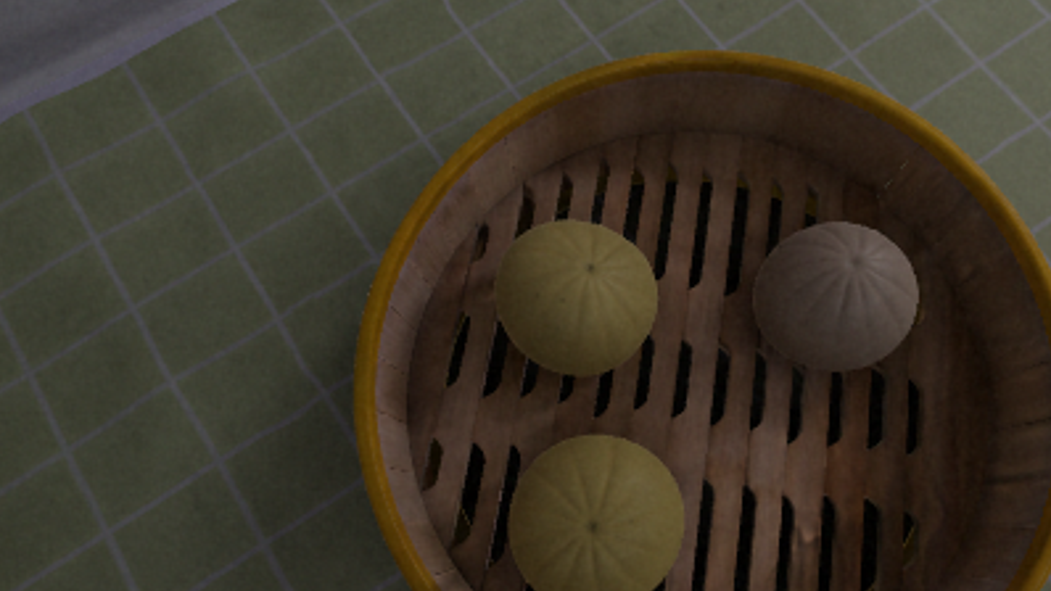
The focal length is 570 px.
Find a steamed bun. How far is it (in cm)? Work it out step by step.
Position in the image: (848, 270)
Edges: (781, 242), (889, 350)
Span in pixels = √((889 - 781)² + (350 - 242)²) = 153 px
Real span ≈ 5.0 cm
Distance from the camera = focal length × real span / span in pixels = 570 × 5.0 / 153 = 18.6 cm
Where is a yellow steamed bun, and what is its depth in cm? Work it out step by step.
Position in the image: (582, 489)
Edges: (507, 525), (683, 525)
Span in pixels = 683 - 507 = 176 px
Real span ≈ 5.3 cm
Distance from the camera = focal length × real span / span in pixels = 570 × 5.3 / 176 = 17.2 cm
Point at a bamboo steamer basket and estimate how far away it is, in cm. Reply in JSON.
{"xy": [608, 117], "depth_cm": 21.8}
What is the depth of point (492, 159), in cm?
20.3
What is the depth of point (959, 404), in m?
0.207
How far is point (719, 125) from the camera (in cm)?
22.9
